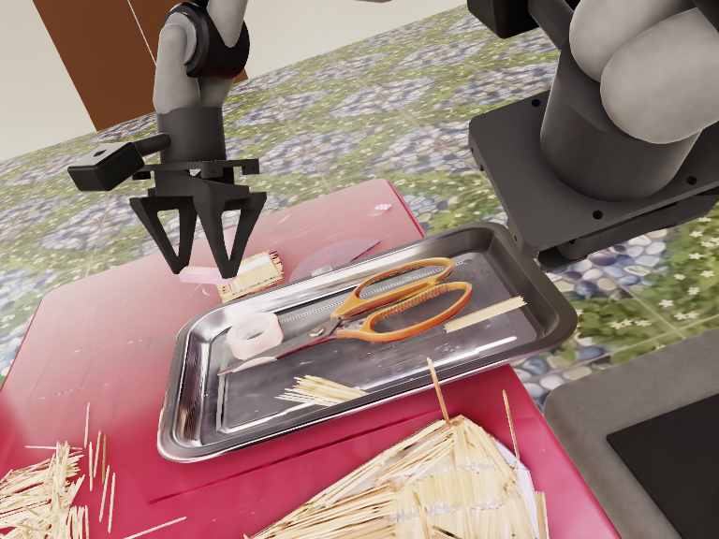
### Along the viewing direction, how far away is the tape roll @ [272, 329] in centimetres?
60.5cm

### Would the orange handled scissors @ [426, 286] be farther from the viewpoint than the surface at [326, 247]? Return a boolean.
False

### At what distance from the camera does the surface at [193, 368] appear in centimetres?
60.5cm

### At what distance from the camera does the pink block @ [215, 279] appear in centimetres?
62.5cm

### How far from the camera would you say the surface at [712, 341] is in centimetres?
93.0cm

